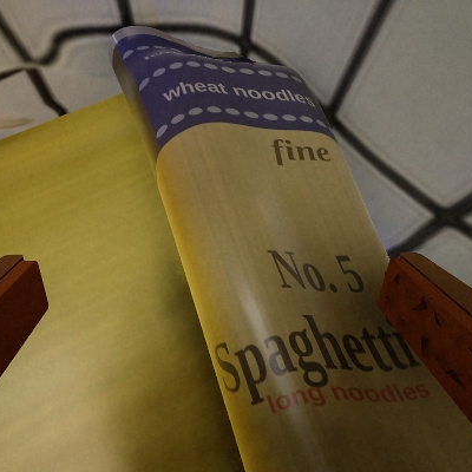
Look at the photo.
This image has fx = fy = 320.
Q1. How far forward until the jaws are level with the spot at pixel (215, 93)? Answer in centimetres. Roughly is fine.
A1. Roughly 6 cm ahead of the tips.

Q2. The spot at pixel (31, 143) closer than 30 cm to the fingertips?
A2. Yes

